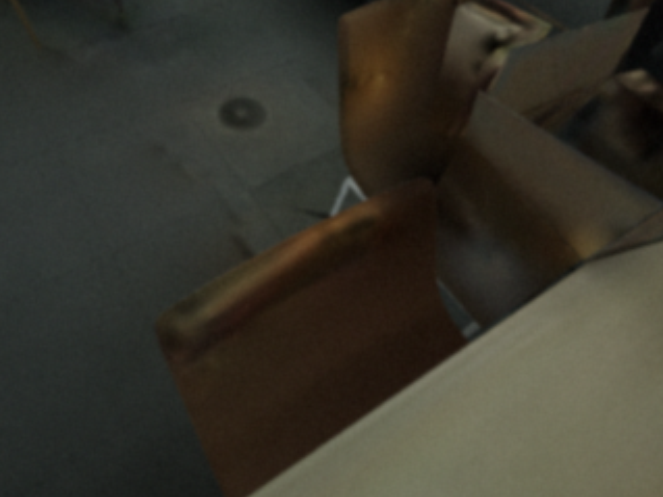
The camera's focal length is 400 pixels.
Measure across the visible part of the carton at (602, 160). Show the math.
True size ≈ 27.2 cm
Endpoints: (548, 37), (640, 247)
Size in pixels = √((640 - 548)² + (247 - 37)²) = 229 px
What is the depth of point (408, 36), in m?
0.77
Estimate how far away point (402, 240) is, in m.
0.54
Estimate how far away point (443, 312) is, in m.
0.67
